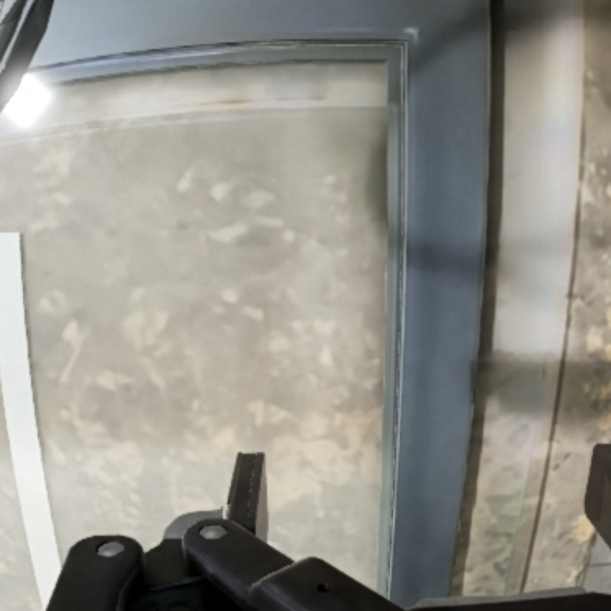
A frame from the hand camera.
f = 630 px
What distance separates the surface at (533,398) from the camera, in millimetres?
308 millimetres

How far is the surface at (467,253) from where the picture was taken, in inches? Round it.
11 inches

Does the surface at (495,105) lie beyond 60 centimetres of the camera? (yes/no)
no

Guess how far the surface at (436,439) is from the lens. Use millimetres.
296 millimetres

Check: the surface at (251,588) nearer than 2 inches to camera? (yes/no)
no

